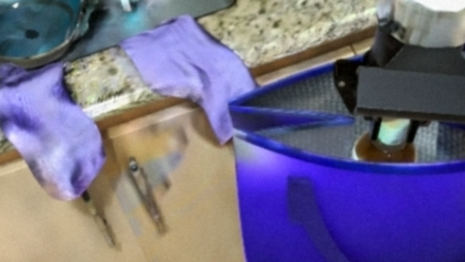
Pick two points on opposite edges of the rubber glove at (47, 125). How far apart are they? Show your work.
True size ~ 9.7 cm
Edge pixels: (13, 144), (80, 108)
Size in the image = sqrt((80 - 13)**2 + (144 - 108)**2) = 76 px
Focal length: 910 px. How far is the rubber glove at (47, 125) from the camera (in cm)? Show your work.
Distance from the camera = focal length * true size / size in the image = 910 * 9.7 / 76 = 116.1 cm
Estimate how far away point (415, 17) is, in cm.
69.6
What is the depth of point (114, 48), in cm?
121.5
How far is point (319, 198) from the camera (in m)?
0.93
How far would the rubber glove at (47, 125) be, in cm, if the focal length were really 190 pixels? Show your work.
Distance from the camera = focal length * true size / size in the image = 190 * 9.7 / 76 = 24.2 cm
